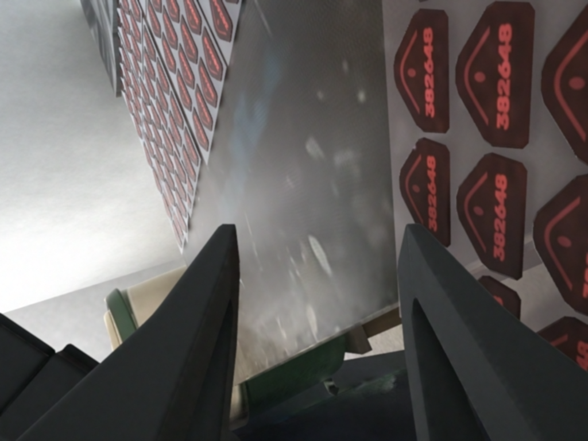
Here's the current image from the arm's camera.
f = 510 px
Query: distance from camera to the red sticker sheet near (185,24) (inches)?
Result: 14.7 inches.
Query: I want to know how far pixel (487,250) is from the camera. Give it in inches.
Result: 6.2 inches.
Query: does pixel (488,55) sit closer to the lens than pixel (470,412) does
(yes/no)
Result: No.
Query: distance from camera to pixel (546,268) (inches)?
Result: 5.5 inches.
